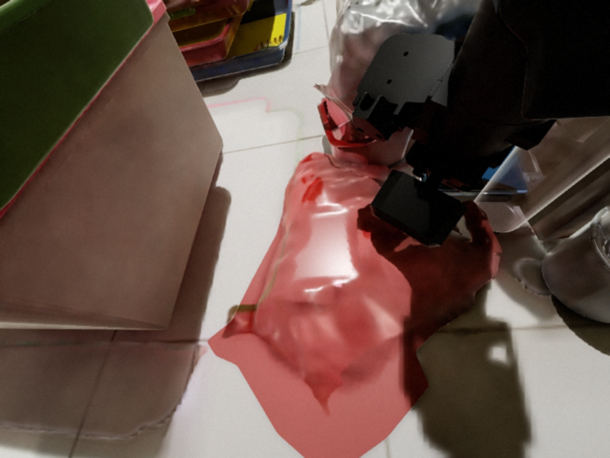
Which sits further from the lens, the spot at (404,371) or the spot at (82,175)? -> The spot at (404,371)
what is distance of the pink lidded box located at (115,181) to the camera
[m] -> Approx. 0.210m
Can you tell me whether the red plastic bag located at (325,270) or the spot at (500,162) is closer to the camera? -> The spot at (500,162)
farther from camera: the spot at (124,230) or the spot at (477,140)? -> The spot at (124,230)
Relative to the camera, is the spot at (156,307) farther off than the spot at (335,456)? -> Yep
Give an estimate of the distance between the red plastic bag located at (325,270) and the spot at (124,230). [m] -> Approx. 0.192m
